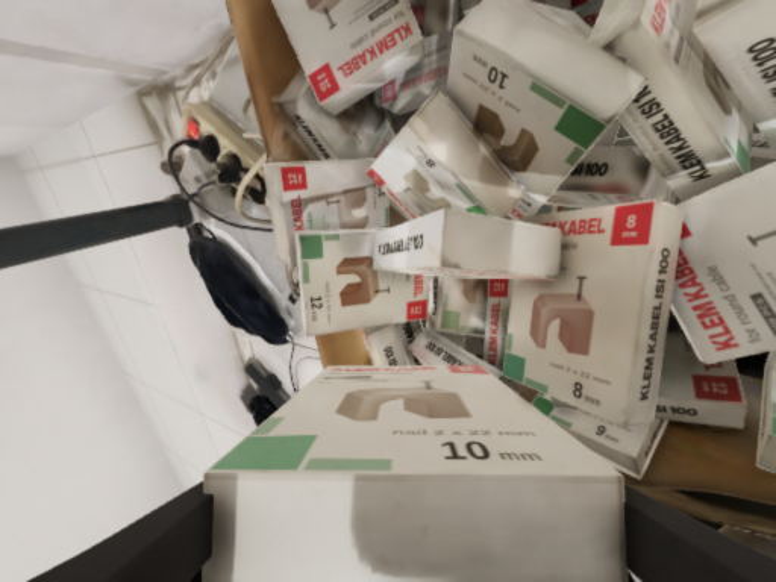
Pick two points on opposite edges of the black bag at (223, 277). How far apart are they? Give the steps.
Actual size ≈ 23.6 cm
Endpoints: (192, 237), (276, 345)
Size in pixels = √((276 − 192)² + (345 − 237)²) = 137 px
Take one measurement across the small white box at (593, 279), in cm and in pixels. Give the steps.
Actual size ≈ 9.0 cm
Endpoints: (576, 407), (604, 206)
Size in pixels = √((604 − 576)² + (407 − 206)²) = 203 px
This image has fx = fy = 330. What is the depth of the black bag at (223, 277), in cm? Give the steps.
Depth = focal length × actual size ÷ size in pixels = 330 × 23.6 ÷ 137 = 56.8 cm
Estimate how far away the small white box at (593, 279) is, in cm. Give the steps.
Depth = focal length × actual size ÷ size in pixels = 330 × 9.0 ÷ 203 = 14.6 cm
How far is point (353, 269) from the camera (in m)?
0.216
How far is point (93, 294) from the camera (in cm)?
120.9
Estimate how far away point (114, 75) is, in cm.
53.1
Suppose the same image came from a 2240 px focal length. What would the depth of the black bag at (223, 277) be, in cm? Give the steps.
Depth = focal length × actual size ÷ size in pixels = 2240 × 23.6 ÷ 137 = 385.9 cm
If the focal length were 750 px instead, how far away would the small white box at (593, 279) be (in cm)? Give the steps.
Depth = focal length × actual size ÷ size in pixels = 750 × 9.0 ÷ 203 = 33.3 cm
